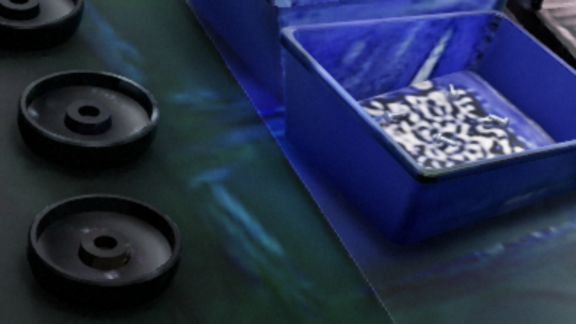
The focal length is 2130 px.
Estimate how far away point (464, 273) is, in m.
0.944
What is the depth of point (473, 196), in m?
0.948
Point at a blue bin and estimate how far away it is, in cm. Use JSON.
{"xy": [568, 112], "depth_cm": 102.2}
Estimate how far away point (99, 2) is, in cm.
109.9
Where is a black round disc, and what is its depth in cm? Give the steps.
Pixel: (109, 111)
Endpoints: (17, 119), (158, 119)
Size in pixels = 158 - 17 = 141 px
True size ~ 6.3 cm
Distance from the camera = focal length * true size / size in pixels = 2130 * 6.3 / 141 = 95.2 cm
